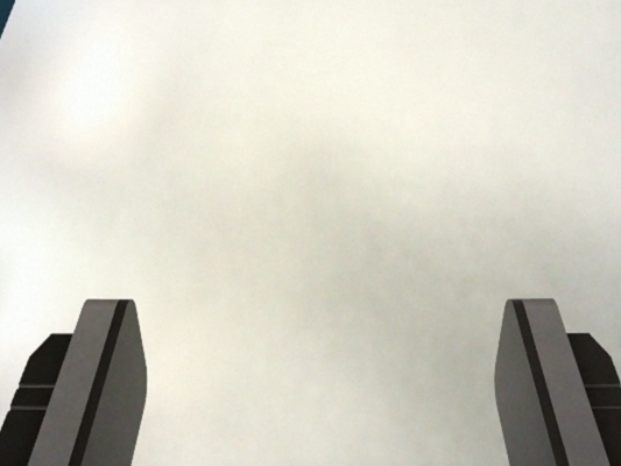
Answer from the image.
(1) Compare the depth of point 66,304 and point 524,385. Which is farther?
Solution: point 66,304
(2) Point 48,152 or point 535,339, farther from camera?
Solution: point 48,152
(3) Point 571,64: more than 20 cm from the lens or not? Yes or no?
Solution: yes
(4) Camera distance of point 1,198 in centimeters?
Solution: 38.9 cm
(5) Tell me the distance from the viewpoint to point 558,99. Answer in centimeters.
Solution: 37.3 cm
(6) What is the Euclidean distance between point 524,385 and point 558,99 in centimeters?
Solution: 27.0 cm
